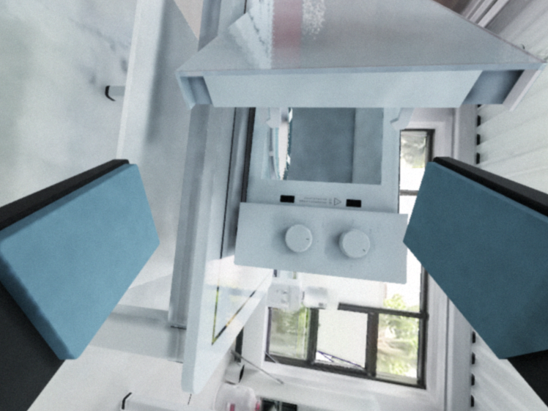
From the camera, how far is the white microwave oven at (382, 57)? Use inches. Number only.
6.3
Can you tell how far the spot at pixel (205, 374) is from the camera? Use inches. Number only.
12.5
Compute the depth of the spot at pixel (270, 213) in camera coordinates. Use inches. Number only.
13.6
Give the range difference of the spot at pixel (210, 347) relative to the spot at pixel (377, 102). Use inches. Number only.
6.2
Need the closer of the spot at pixel (360, 239) and the spot at pixel (258, 281) to the camera.
spot at pixel (360, 239)
From the camera, how far is the spot at pixel (475, 257)? Use inches. Number only.
2.0
